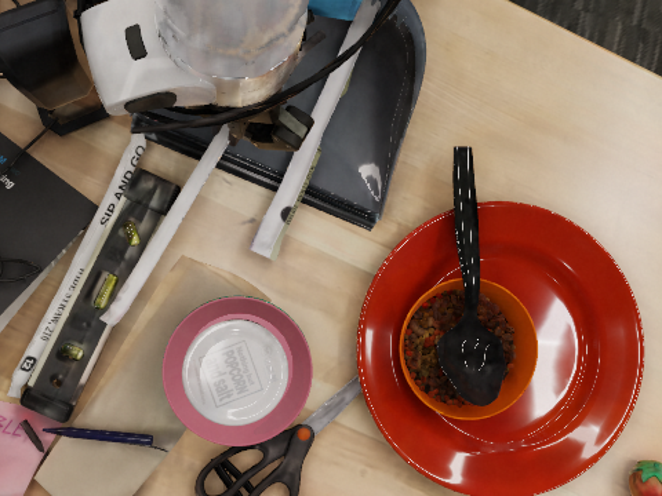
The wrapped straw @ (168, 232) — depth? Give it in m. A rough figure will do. 0.68 metres.
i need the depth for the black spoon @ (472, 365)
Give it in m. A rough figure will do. 0.70 metres.
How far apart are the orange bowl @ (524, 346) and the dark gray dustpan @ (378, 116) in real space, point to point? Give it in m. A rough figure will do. 0.24 metres.
